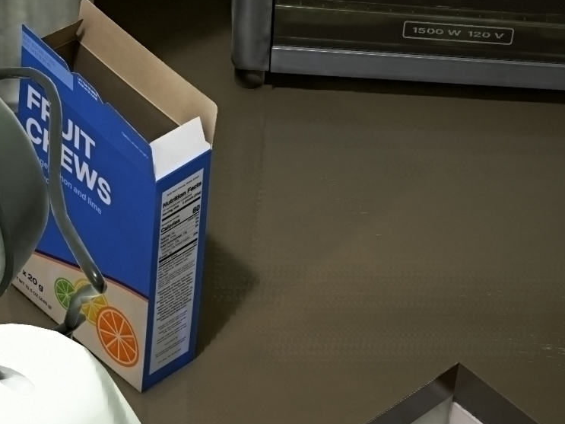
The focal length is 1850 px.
Prompt: Less than 3 m from the camera: is that where the point at x=109, y=320 is?
Response: yes

Prompt: Less than 4 m from the camera: is that where the point at x=436, y=128 is?
Response: yes

Prompt: Less than 3 m from the camera: is that where the point at x=37, y=153 is?
Response: yes

Prompt: Less than 2 m from the camera: is that where the point at x=61, y=33 is?
Response: yes

Prompt: Less than 1.2 m from the camera: is that where the point at x=313, y=231 is?
Response: no

Prompt: Less than 3 m from the camera: is that where the point at x=564, y=82 is?
Response: yes

Prompt: depth from camera for the point at x=535, y=162
Answer in m.
Response: 1.68 m

